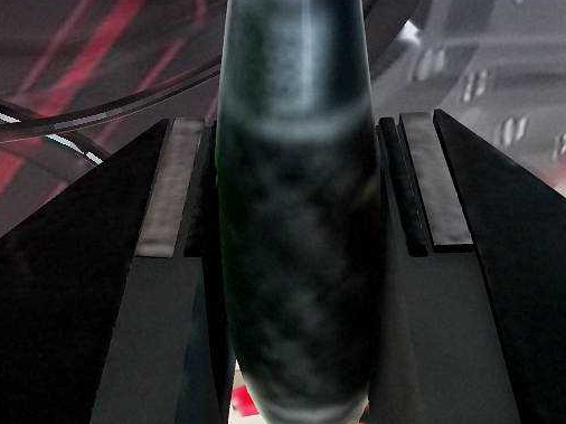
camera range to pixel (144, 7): 15.2 cm.
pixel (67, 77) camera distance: 15.9 cm.
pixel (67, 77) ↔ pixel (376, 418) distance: 11.2 cm.
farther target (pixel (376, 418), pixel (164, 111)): Pixel (164, 111).
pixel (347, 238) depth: 6.4 cm.
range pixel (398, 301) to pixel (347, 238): 1.0 cm.
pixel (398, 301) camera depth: 5.5 cm.
